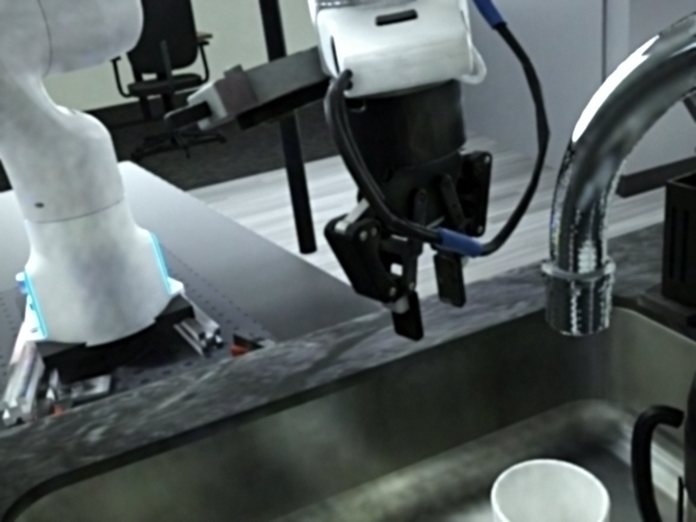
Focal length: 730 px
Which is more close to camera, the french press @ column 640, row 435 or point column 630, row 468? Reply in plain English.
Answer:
The french press @ column 640, row 435.
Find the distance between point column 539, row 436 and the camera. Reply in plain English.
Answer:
About 700 millimetres.
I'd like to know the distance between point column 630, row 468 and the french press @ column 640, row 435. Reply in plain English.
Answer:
Around 288 millimetres, point to point.
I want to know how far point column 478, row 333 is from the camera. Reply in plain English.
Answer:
I'd say 641 millimetres.
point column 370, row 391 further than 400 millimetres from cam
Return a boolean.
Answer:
true
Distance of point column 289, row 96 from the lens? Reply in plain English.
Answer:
Looks like 459 millimetres.
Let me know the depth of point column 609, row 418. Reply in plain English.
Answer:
Somewhere near 708 millimetres.
